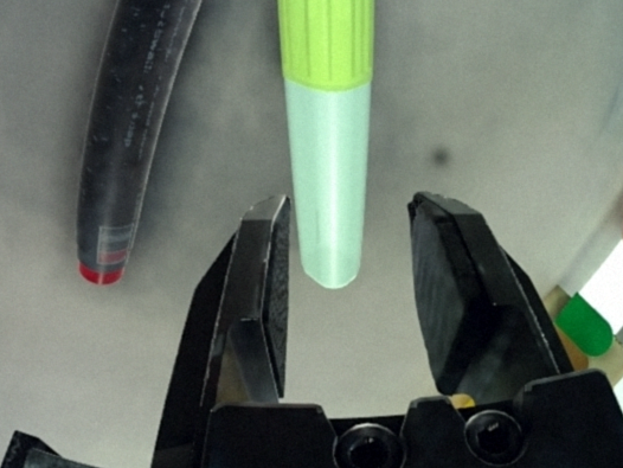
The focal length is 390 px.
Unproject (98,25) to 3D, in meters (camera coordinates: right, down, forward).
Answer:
(-0.052, -0.050, 0.075)

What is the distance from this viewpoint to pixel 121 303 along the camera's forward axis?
0.131 meters

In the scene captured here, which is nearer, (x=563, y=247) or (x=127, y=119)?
(x=127, y=119)

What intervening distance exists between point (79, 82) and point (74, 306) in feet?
0.264

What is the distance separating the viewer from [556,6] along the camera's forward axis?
133 millimetres

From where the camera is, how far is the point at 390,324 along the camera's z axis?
234 millimetres

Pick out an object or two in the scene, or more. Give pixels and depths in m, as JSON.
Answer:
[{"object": "green highlighter marker", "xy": [321, 197], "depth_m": 0.115}]

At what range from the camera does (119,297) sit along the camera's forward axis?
0.129 meters

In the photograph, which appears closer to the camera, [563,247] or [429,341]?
[429,341]

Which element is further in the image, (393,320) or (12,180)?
(393,320)

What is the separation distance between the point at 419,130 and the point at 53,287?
0.147 meters

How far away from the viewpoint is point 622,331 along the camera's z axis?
0.551 metres

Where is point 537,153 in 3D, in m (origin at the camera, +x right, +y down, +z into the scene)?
(0.131, -0.045, 0.196)

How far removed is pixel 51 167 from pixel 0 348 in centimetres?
8.6

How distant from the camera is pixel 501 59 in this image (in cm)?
13.9

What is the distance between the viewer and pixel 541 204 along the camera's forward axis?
0.785 ft

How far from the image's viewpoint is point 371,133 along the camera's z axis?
13.5 centimetres

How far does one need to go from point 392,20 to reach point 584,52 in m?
0.140
